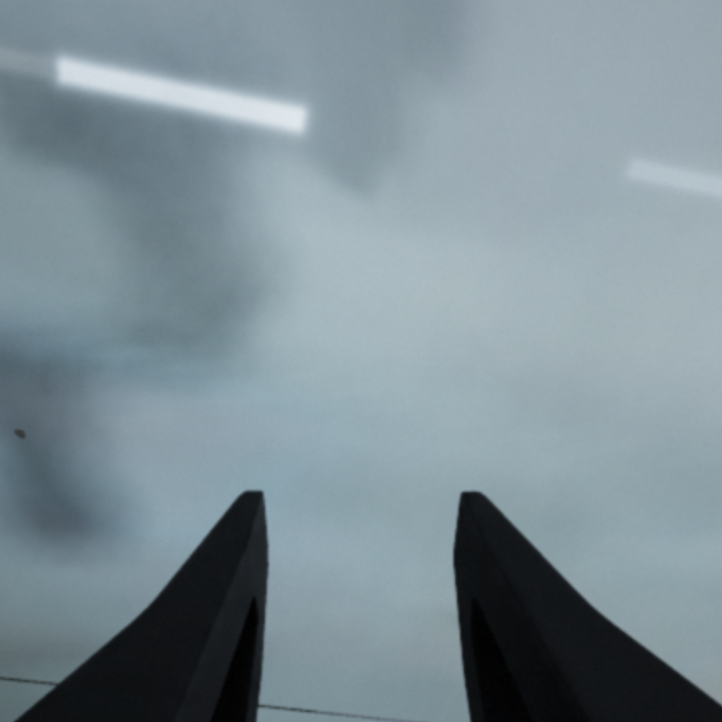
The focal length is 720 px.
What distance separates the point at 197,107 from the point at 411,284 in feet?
0.190

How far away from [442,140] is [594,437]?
0.092m

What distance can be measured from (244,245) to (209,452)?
0.210 feet

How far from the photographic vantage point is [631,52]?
13.4 cm

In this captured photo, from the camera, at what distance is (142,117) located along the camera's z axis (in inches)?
5.47

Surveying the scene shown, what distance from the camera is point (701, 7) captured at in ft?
0.424

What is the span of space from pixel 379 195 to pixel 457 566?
0.078 metres

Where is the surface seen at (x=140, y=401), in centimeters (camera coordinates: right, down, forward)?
(-5.6, 1.0, 18.2)

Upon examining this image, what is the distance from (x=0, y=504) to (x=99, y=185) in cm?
10.9

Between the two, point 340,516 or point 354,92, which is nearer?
point 354,92

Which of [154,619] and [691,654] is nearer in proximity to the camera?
[154,619]

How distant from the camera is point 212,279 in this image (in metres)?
0.161

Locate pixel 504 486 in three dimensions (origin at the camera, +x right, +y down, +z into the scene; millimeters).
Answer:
(40, 35, 202)

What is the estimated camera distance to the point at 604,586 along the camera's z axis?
0.231 meters

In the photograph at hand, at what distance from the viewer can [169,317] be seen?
167 mm

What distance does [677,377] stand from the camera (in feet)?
0.589

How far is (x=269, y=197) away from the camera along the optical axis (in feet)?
0.490

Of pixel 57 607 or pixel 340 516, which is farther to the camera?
pixel 57 607

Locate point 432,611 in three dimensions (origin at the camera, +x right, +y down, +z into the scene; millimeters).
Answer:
(24, 83, 239)

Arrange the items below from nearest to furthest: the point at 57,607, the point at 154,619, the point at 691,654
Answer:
the point at 154,619 → the point at 57,607 → the point at 691,654

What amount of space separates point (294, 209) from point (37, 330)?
6.9 cm

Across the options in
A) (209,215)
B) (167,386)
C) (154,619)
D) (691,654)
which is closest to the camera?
(154,619)

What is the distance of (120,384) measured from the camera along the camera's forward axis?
17.9 centimetres
